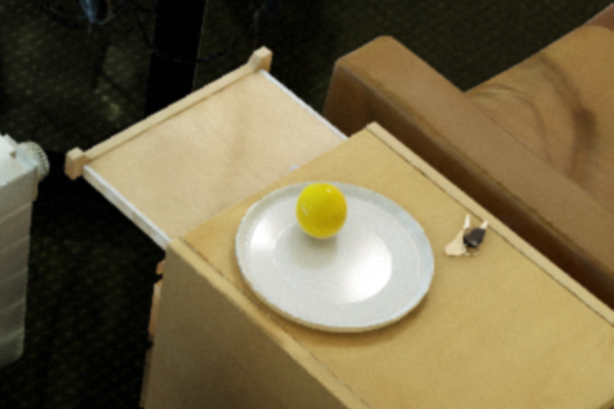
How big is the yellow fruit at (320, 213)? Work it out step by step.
Actual size ~ 7.4 cm
Endpoints: (320, 183), (320, 238)
Size in the image = 238 - 183 = 55 px
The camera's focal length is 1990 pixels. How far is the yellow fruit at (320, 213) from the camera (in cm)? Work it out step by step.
Depth = focal length * actual size / size in the image = 1990 * 7.4 / 55 = 267.7 cm
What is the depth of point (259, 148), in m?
2.87
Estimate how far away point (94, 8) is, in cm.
266.2
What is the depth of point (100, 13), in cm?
266.8
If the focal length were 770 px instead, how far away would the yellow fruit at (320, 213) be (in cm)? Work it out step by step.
Depth = focal length * actual size / size in the image = 770 * 7.4 / 55 = 103.6 cm
